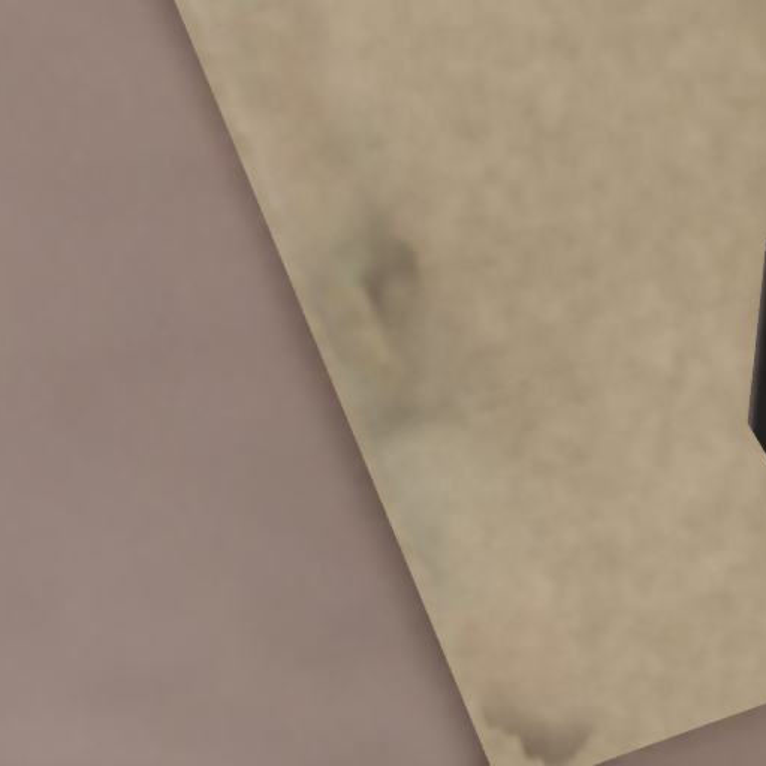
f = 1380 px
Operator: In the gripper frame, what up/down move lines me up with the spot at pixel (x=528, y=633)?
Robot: down by 5.4 cm
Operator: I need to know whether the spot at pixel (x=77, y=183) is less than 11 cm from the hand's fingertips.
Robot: yes
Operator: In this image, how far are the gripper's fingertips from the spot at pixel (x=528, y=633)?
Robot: 7.2 cm
